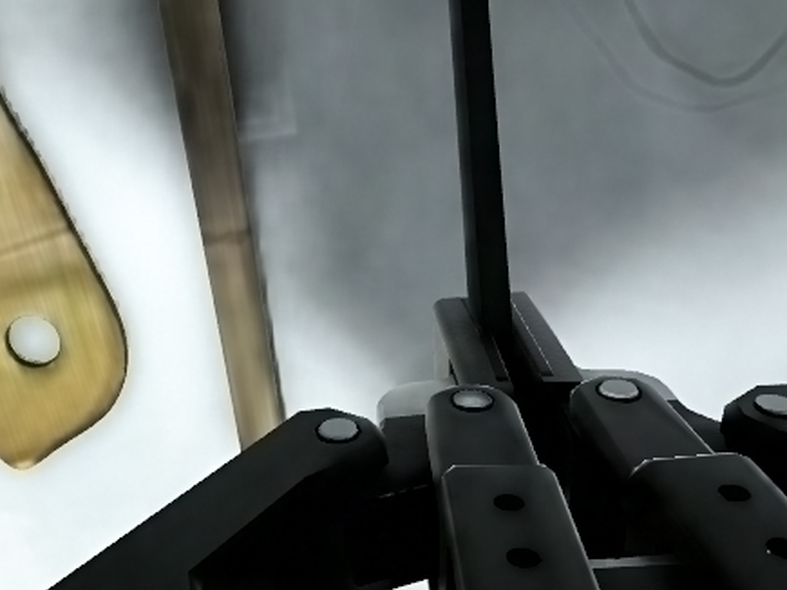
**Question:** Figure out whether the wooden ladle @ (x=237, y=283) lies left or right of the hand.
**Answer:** left

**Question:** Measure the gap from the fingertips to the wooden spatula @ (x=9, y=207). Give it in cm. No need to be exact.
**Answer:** 20

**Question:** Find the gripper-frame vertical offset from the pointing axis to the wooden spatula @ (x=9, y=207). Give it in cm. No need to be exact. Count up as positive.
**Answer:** -2

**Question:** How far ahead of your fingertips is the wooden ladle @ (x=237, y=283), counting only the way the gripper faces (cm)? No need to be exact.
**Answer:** 14

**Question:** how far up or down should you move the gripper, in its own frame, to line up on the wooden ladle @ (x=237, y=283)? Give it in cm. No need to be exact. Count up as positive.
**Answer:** -4

